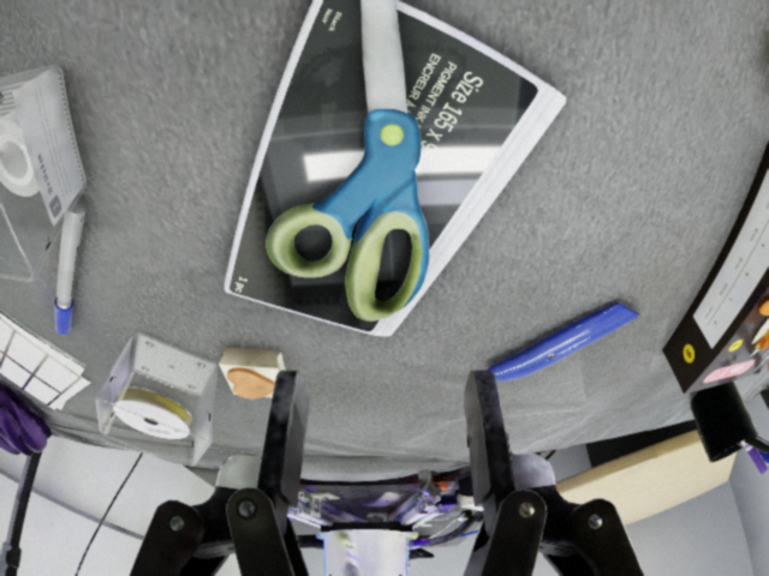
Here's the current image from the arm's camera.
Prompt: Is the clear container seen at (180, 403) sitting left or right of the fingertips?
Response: left

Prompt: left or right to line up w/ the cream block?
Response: left

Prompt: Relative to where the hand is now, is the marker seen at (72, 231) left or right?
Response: left

